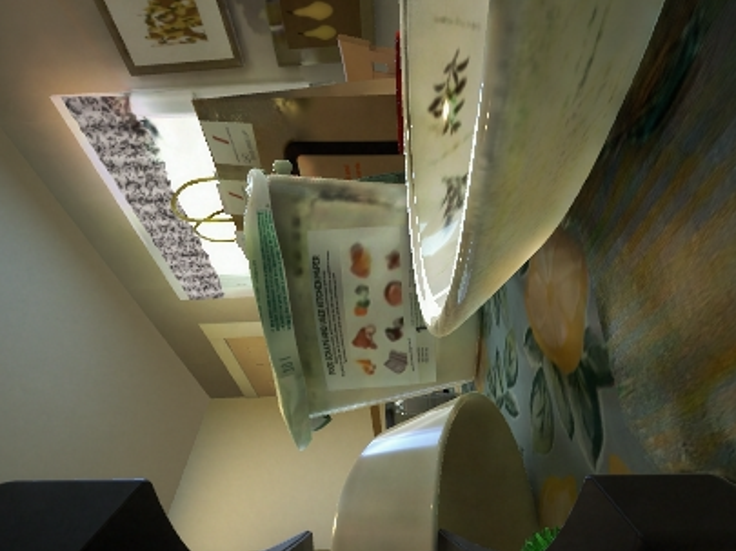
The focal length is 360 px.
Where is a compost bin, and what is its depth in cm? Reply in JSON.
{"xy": [338, 315], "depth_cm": 33.2}
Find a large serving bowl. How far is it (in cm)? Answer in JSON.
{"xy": [567, 70], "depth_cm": 6.4}
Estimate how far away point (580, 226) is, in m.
0.16
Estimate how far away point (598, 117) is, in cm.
8.4
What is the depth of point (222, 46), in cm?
138.8
